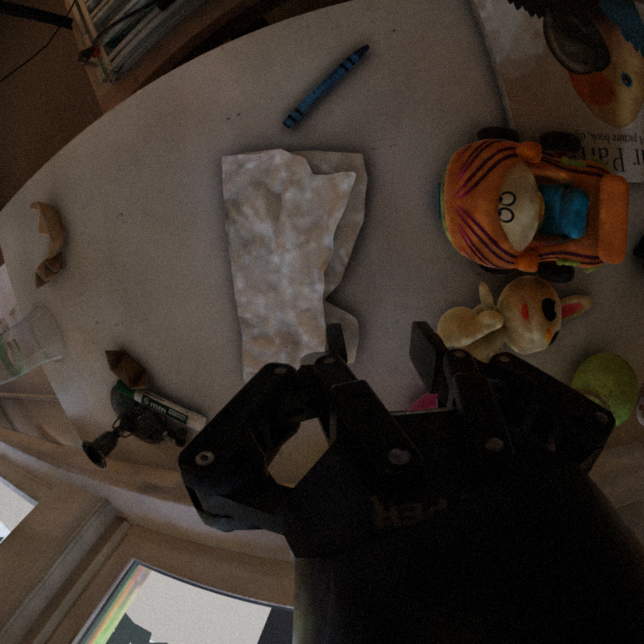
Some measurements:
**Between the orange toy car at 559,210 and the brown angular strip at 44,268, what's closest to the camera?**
The orange toy car

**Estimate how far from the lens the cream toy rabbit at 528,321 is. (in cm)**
18.5 cm

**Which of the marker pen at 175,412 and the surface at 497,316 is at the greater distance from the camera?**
The marker pen at 175,412

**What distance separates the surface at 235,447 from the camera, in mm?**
81 mm

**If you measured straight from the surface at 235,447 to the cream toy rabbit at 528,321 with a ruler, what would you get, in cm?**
19.0 cm

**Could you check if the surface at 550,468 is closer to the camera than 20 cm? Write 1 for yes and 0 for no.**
1

